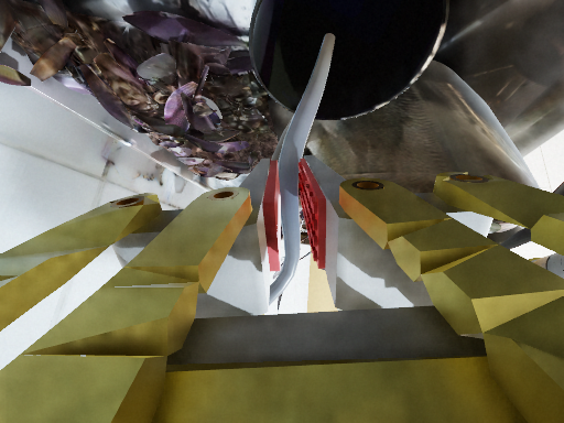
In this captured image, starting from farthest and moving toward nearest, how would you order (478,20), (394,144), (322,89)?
(478,20) → (394,144) → (322,89)

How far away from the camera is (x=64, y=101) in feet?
0.772

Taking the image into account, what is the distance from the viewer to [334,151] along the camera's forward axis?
0.151 m

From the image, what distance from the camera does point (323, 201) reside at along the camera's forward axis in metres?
0.053

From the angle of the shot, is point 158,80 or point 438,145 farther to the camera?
point 158,80

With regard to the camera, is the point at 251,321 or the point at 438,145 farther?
the point at 438,145

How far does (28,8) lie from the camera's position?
0.611ft

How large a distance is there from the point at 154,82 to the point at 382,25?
19.7 cm

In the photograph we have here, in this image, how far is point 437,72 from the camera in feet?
0.572

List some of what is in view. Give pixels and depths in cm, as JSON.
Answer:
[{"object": "purple leaf", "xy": [172, 117], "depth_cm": 23.9}]

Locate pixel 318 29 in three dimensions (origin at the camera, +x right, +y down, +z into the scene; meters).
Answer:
(0.026, -0.128, 0.151)

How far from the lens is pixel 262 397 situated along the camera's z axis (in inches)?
0.62

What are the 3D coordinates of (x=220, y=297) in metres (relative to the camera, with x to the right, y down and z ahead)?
(-0.014, 0.019, 0.048)

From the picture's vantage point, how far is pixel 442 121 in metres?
0.141

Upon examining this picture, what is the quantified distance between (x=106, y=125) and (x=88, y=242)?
0.330 m

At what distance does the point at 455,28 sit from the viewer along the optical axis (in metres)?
0.171

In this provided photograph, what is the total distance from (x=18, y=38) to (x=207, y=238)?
0.323m

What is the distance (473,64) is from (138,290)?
11.60 inches
